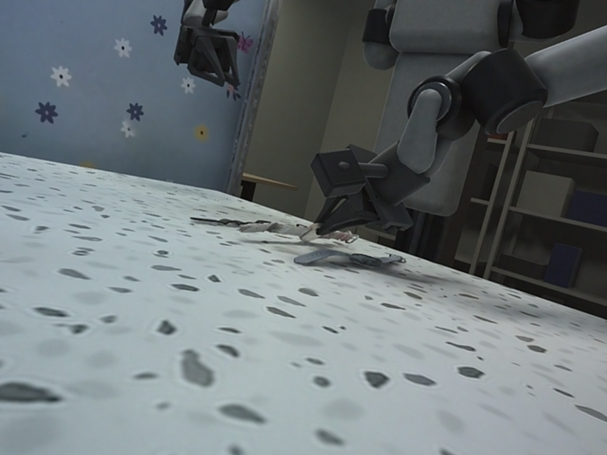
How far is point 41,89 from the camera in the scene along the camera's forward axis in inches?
34.19

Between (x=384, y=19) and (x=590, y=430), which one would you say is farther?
(x=384, y=19)

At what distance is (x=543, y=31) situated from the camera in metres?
0.765

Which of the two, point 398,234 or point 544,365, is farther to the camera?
point 398,234

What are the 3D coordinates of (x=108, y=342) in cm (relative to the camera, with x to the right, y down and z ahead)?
(-7.5, 4.4, 18.5)

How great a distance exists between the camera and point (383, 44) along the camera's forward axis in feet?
3.129

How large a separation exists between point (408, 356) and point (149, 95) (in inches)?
36.25

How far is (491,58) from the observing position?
1.452ft

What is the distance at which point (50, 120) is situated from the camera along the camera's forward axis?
35.11 inches

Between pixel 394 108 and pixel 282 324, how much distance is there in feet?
2.356

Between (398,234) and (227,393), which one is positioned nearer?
(227,393)

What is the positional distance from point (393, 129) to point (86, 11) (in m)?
0.610

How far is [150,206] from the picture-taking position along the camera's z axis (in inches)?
22.66

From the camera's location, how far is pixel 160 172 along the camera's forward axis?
108.3cm

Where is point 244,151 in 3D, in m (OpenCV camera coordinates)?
(-0.147, -0.189, 1.200)

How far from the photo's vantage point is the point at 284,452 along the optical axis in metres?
0.141

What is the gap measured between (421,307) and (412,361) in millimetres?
142

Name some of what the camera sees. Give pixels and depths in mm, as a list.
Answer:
- pink wristwatch (303, 232): 572 mm
- grey wristwatch (314, 254): 461 mm
